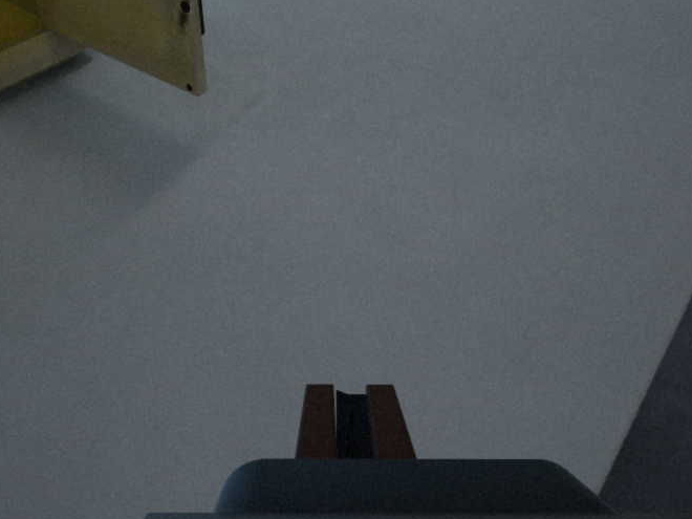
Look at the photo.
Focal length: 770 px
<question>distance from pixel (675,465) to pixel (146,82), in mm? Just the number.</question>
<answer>1065</answer>
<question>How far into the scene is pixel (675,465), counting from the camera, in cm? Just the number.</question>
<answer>121.3</answer>
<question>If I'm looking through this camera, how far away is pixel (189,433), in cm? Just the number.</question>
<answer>28.5</answer>
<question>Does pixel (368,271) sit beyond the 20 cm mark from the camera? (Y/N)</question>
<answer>Y</answer>
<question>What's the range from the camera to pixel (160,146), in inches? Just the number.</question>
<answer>16.3</answer>
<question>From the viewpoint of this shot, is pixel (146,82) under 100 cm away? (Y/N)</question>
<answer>Y</answer>
